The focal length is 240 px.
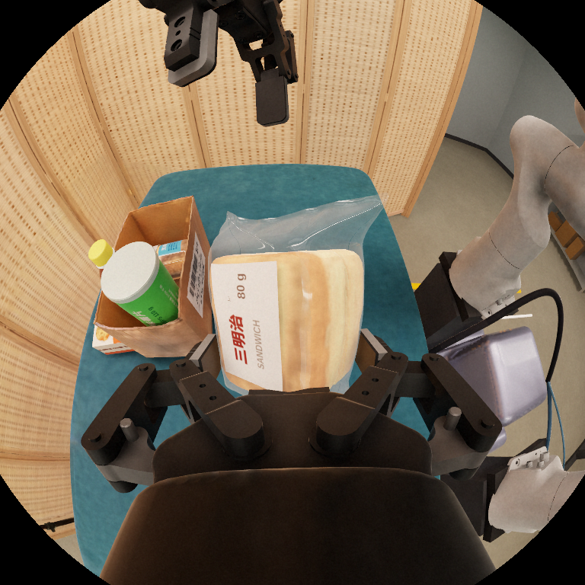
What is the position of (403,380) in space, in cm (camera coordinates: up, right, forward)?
(-4.1, 5.1, 9.7)

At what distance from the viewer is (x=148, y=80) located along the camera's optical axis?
610 mm

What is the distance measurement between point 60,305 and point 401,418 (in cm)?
122.8

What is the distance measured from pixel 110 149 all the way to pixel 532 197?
1598 mm

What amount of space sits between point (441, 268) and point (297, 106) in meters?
0.881

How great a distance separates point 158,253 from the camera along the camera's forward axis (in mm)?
386

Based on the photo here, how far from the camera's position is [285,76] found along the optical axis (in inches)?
4.70

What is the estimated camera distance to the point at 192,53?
0.051m

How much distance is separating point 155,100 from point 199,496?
1.300 metres

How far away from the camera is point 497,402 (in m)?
0.312

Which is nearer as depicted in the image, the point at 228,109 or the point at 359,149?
the point at 228,109

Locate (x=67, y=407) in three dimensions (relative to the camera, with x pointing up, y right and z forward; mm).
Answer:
(-551, -1076, 669)

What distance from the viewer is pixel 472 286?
15.26 inches

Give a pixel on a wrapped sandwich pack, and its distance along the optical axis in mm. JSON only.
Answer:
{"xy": [275, 334], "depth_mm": 106}

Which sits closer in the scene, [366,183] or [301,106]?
[366,183]

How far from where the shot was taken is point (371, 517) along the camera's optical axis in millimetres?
17

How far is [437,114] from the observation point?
35.72 inches

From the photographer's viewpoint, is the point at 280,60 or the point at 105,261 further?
the point at 105,261
